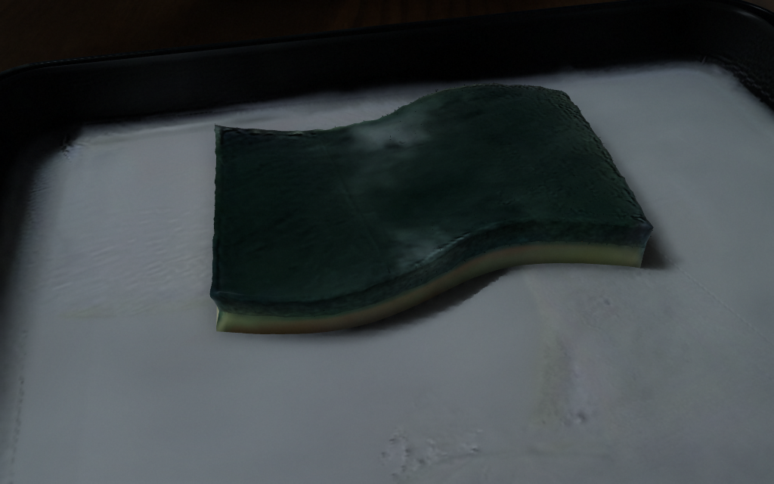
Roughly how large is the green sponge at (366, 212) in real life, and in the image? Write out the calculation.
Real size ≈ 11.0 cm
Edge pixels: (213, 238), (619, 171)
Size in the image = √((619 - 213)² + (238 - 171)²) = 411 px
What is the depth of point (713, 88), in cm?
23.3
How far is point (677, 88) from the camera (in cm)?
23.3
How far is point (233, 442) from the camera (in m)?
0.138
